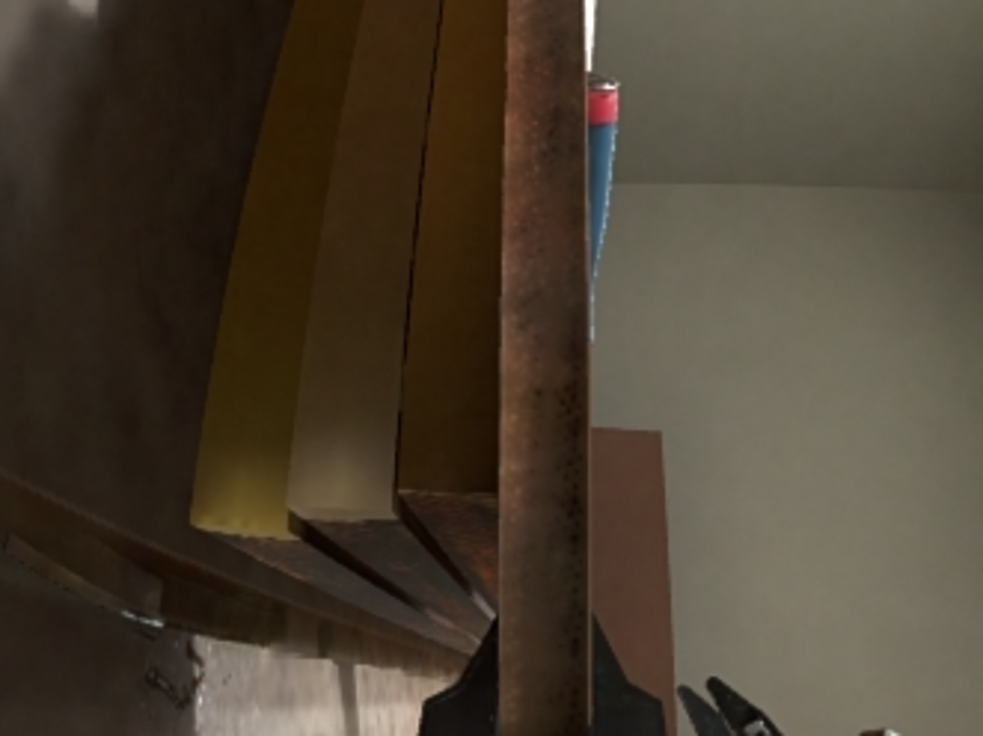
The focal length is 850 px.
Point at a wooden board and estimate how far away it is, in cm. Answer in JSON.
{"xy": [533, 728], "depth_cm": 11.7}
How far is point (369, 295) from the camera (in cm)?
16.9
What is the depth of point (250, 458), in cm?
15.5
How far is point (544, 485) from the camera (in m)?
0.126
